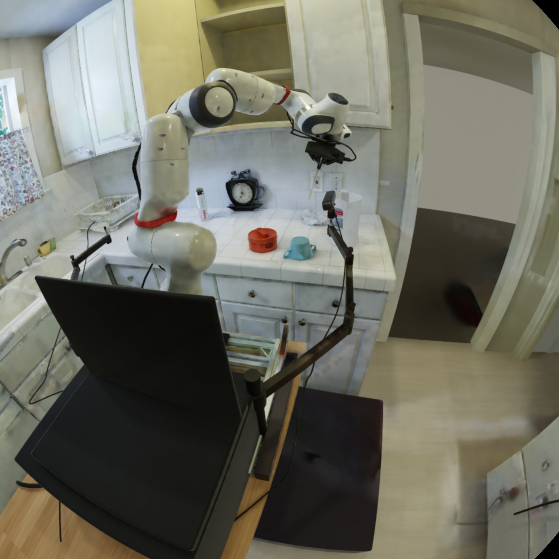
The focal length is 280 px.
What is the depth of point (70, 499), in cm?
27.9
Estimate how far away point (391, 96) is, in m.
0.989
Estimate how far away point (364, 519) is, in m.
0.655
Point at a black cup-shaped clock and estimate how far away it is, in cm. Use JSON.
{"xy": [246, 187], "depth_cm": 146.7}
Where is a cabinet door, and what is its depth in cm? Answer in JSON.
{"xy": [96, 62], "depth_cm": 99.7}
